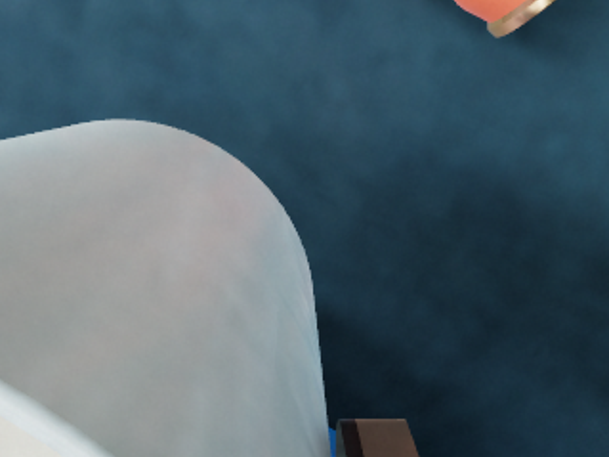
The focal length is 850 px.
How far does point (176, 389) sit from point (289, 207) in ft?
0.767

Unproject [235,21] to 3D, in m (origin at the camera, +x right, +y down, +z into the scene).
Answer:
(-0.022, -0.065, 0.271)

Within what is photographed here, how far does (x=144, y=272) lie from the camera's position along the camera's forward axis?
65mm

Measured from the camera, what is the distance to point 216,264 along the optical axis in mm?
81

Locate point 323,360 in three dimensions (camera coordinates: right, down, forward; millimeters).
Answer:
(7, 46, 299)

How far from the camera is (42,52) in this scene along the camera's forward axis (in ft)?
0.907

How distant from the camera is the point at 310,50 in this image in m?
0.272

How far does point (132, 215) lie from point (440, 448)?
0.820ft

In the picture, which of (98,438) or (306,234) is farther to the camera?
(306,234)

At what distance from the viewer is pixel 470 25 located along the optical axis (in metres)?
0.268

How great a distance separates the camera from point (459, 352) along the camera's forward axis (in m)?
0.295

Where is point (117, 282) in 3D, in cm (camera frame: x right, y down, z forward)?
(-1.3, 0.4, 6.0)

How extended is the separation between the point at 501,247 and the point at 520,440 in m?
0.072

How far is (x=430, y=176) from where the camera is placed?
28.0cm

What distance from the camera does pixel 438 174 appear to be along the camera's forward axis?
0.280 m

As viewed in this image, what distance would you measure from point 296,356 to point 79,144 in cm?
3.7

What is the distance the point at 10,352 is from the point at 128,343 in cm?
1.1

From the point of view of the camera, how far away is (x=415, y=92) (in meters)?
0.274

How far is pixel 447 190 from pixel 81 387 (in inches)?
9.65
